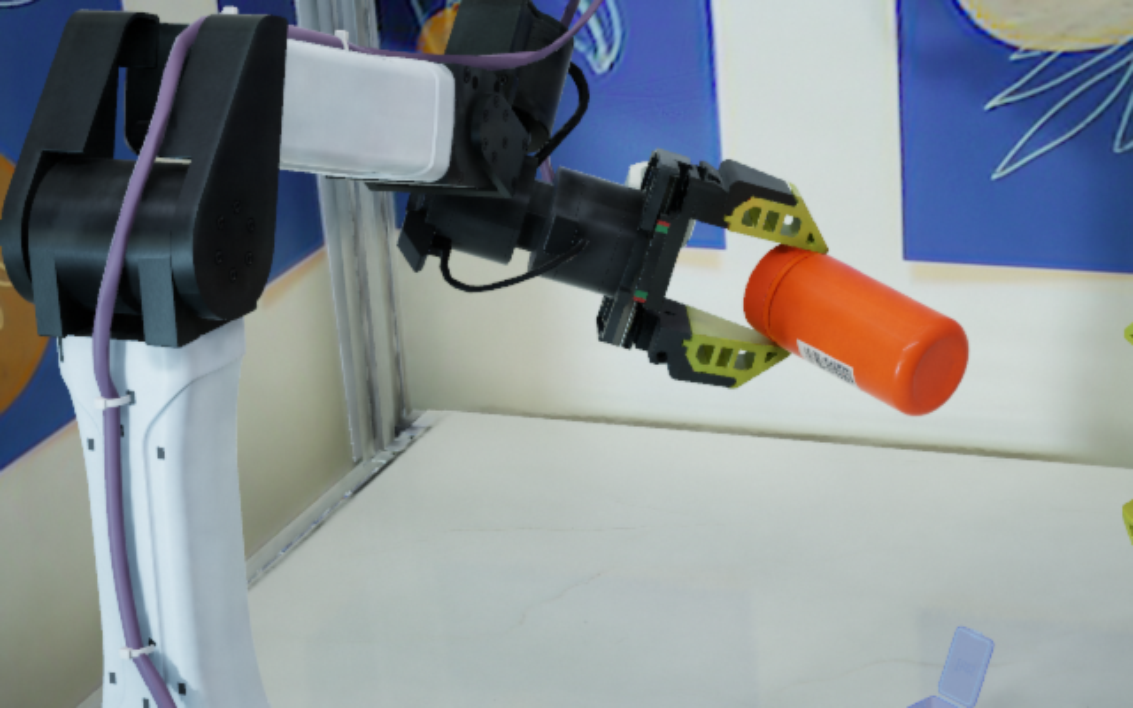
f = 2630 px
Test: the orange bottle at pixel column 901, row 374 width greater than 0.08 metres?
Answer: No.
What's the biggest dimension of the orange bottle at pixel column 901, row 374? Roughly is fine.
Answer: About 0.1 metres.
